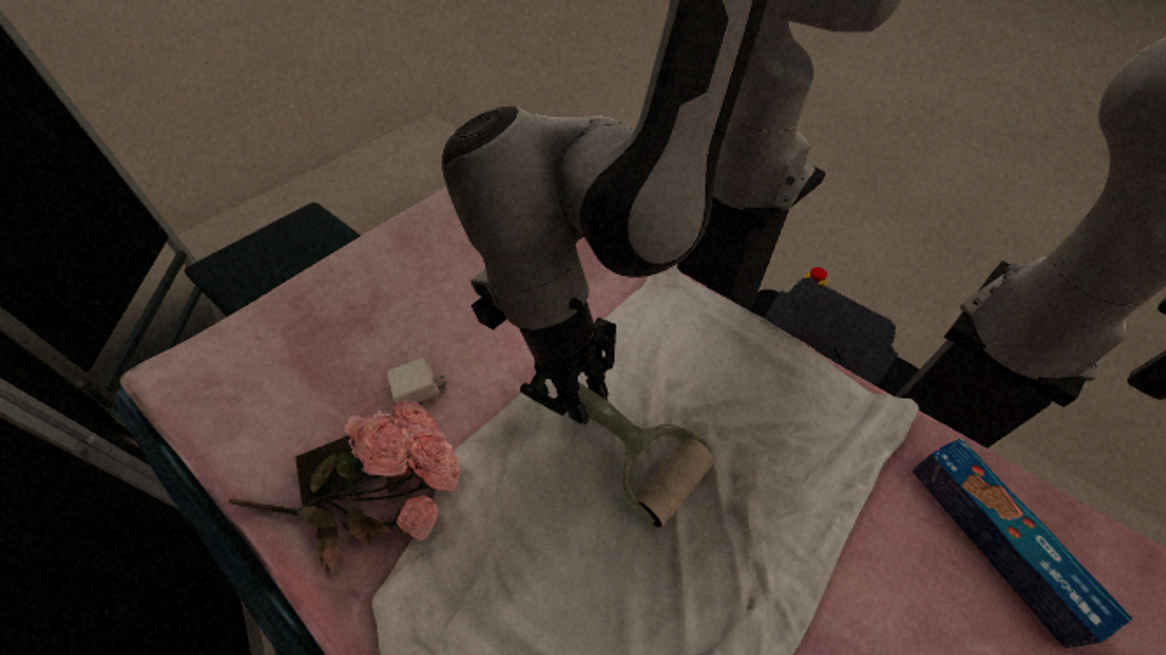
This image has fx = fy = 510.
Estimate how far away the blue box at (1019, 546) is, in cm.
54.1
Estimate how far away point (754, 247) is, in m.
0.966
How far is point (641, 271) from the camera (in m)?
0.390
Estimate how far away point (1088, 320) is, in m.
0.623
